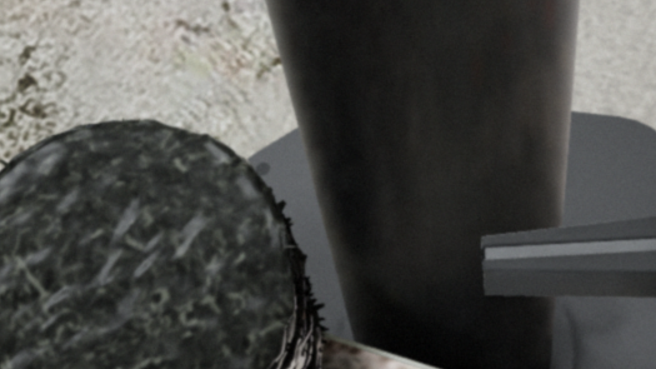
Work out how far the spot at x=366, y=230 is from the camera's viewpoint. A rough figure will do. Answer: 0.72 meters
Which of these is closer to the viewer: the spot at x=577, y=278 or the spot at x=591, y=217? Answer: The spot at x=577, y=278
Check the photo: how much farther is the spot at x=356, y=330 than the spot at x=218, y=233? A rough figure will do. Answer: 0.23 meters
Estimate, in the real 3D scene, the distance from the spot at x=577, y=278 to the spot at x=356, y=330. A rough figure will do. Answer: 0.47 meters
